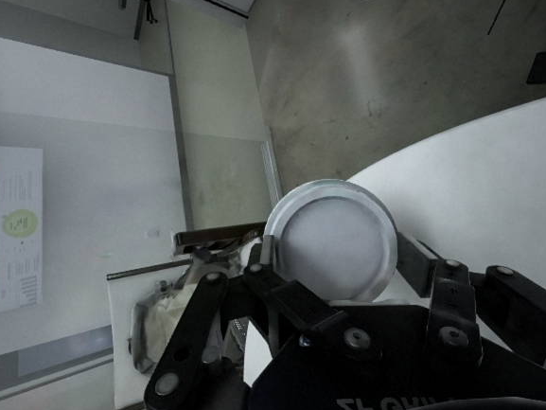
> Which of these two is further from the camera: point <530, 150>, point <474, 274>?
Probably point <530, 150>.
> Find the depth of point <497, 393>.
Maybe 0.063 m.
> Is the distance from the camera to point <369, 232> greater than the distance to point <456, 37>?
No
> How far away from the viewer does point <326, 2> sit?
Depth: 1.237 m.
